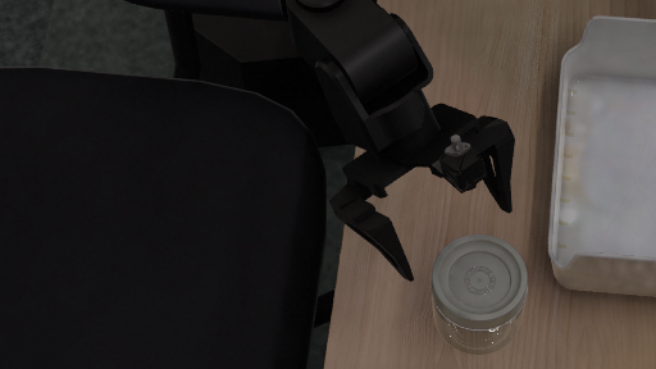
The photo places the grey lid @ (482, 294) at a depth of 5.6 ft.
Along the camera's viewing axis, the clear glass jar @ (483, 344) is 5.7 ft out.
